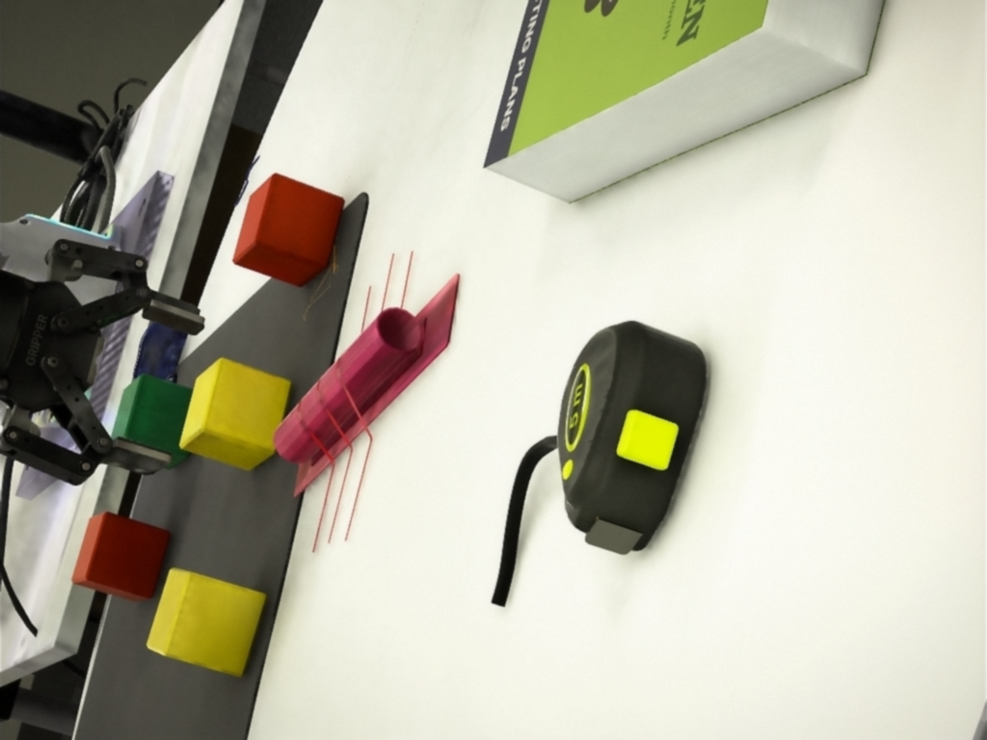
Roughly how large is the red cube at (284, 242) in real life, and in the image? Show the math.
Actual size ≈ 6.6 cm
Edge pixels: (272, 277), (305, 184)
Size in pixels = √((305 − 272)² + (277 − 184)²) = 99 px
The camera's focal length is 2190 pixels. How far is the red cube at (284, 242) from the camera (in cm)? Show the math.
Depth = focal length × actual size / size in pixels = 2190 × 6.6 / 99 = 146.0 cm
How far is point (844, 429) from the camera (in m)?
0.719
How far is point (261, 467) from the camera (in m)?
1.375
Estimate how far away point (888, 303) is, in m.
0.720
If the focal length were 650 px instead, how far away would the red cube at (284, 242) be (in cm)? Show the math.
Depth = focal length × actual size / size in pixels = 650 × 6.6 / 99 = 43.3 cm
